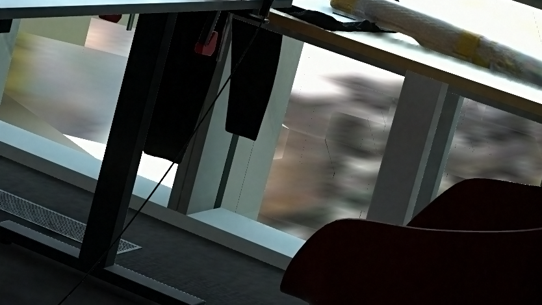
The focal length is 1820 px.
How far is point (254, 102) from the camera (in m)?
4.883
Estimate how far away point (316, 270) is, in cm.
309.9
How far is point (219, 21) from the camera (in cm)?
439.1
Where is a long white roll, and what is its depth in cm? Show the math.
Pixel: (440, 30)
Edges: (488, 68), (498, 41)
Size in the image = sqrt((498 - 488)^2 + (68 - 41)^2) = 29 px
Real size ≈ 7.0 cm
Distance from the camera = focal length * real size / size in the image = 1820 * 7.0 / 29 = 439.3 cm
